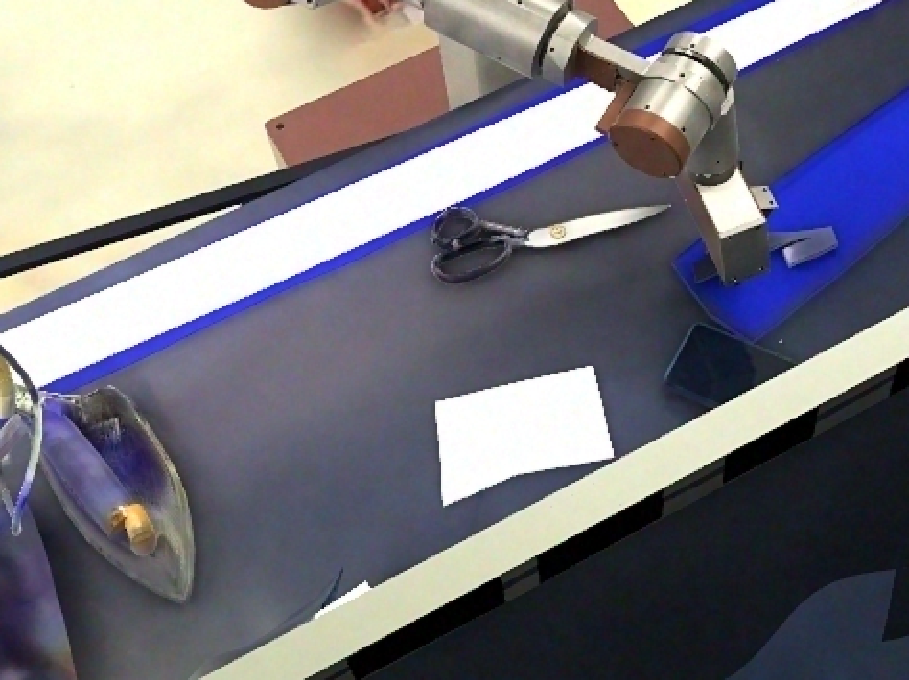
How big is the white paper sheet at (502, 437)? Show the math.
Real size ≈ 15.8 cm
Edge pixels: (439, 453), (603, 412)
Apparent size = sqrt((603 - 439)^2 + (453 - 412)^2) = 169 px
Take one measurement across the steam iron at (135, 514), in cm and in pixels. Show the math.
Real size ≈ 22.2 cm
Edge pixels: (63, 394), (188, 603)
Apparent size = sqrt((188 - 63)^2 + (603 - 394)^2) = 244 px
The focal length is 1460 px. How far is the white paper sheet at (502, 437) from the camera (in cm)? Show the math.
Distance = focal length * real size / apparent size = 1460 * 15.8 / 169 = 136.5 cm
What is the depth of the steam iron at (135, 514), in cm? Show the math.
Distance = focal length * real size / apparent size = 1460 * 22.2 / 244 = 132.8 cm
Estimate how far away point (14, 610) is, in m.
1.25
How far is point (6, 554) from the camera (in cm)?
128.6
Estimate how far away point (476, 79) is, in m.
1.83
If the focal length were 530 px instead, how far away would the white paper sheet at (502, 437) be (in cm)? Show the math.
Distance = focal length * real size / apparent size = 530 * 15.8 / 169 = 49.6 cm
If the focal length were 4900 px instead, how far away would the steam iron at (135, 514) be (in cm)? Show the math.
Distance = focal length * real size / apparent size = 4900 * 22.2 / 244 = 445.8 cm
